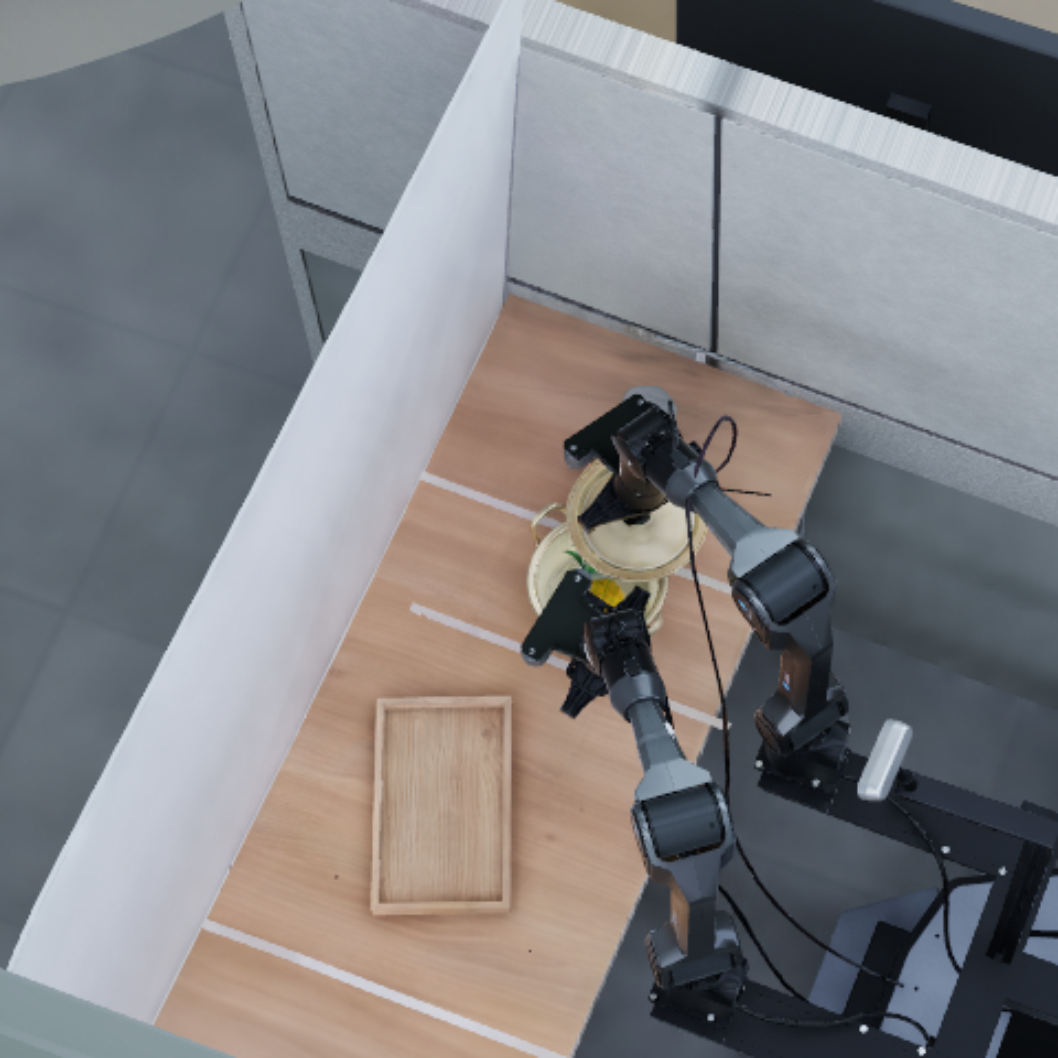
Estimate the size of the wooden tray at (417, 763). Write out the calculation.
Physical size ≈ 26.3 cm
Edge pixels: (440, 697), (440, 914)
Apparent size = 914 − 697 = 217 px
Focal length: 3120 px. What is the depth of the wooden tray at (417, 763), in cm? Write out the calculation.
Depth = focal length × physical size / apparent size = 3120 × 26.3 / 217 = 378.1 cm
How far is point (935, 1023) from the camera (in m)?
4.00
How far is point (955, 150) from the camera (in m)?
3.27
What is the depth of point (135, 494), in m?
4.61
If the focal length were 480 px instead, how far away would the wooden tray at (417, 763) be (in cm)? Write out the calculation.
Depth = focal length × physical size / apparent size = 480 × 26.3 / 217 = 58.2 cm
